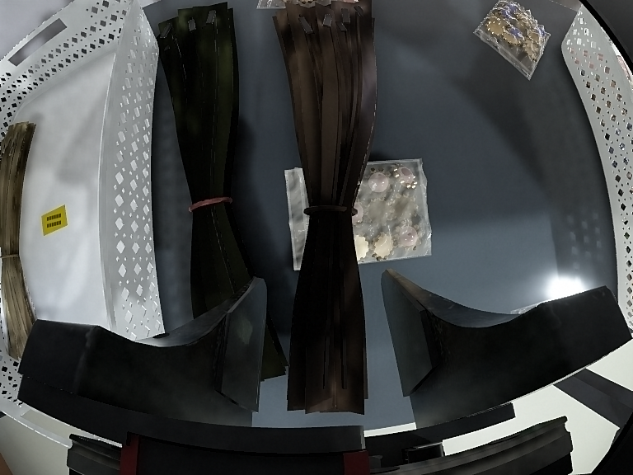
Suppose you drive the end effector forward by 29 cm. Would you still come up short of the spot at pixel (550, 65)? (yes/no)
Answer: No
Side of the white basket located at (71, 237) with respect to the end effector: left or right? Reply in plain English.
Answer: left
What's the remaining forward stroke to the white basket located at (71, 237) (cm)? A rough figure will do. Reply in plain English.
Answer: About 4 cm, forward only.
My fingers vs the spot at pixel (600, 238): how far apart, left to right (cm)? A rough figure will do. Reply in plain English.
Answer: Probably 24 cm to the right.
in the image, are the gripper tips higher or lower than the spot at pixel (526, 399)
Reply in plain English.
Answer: In the image, the gripper tips appear higher than the spot at pixel (526, 399).
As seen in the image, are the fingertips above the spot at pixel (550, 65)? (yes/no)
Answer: No.
